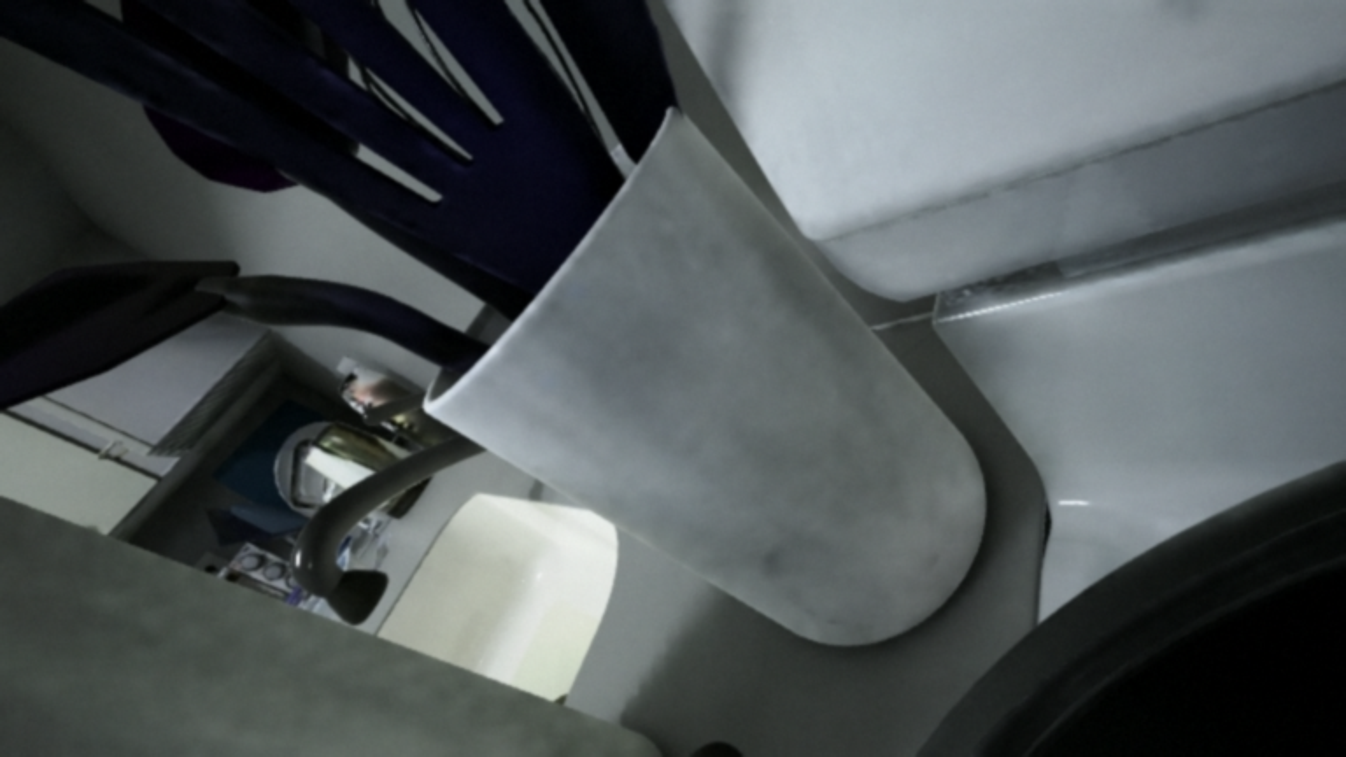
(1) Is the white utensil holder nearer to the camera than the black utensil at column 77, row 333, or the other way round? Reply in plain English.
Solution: Should be the white utensil holder.
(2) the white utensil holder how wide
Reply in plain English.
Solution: The white utensil holder: about 4.0 inches.
